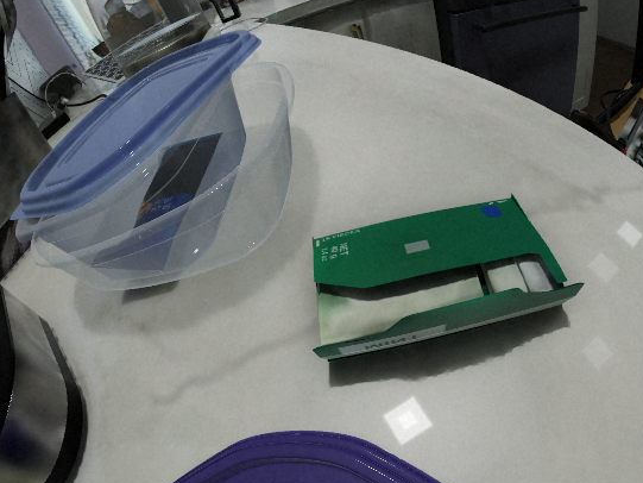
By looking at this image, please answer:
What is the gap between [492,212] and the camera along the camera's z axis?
5.33 inches

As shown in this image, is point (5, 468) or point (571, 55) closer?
point (5, 468)

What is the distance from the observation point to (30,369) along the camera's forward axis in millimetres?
106

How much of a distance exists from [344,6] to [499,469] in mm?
870

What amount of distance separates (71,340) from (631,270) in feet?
0.946

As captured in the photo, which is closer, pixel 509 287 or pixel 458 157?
pixel 509 287

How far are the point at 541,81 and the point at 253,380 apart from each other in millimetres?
1425

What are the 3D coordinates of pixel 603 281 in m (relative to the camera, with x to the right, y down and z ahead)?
(0.114, 0.012, 0.109)

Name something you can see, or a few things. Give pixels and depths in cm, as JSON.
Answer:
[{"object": "clear lunch box", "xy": [248, 190], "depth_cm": 13.7}]

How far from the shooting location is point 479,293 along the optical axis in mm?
116

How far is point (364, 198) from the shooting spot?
0.564 ft

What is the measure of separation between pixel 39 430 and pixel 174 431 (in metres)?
0.061

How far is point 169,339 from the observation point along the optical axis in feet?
0.476

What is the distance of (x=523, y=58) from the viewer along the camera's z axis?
3.089ft

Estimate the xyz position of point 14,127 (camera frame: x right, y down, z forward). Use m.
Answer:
(-0.286, -0.119, 0.229)

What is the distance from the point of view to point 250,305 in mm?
146

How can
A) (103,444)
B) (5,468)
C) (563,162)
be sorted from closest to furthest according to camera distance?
(5,468) < (103,444) < (563,162)

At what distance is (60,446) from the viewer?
0.331ft
